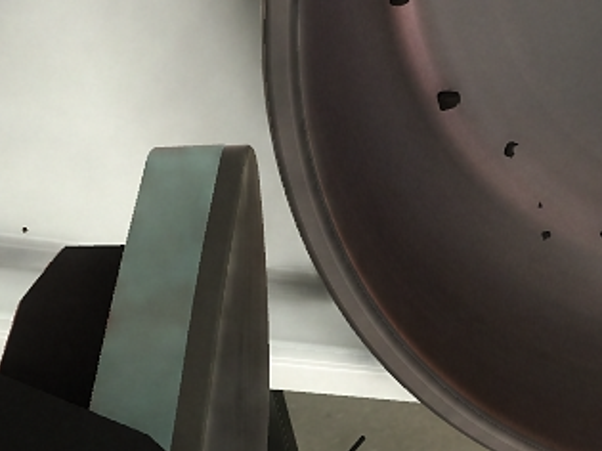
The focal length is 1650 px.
The estimated depth of pixel (x=343, y=343) from the camera is 40.1 cm.
The image puts pixel (x=482, y=209) at a depth of 39.9 cm.
Between pixel (x=530, y=281) and pixel (x=371, y=295), the distance is 7.5 cm.
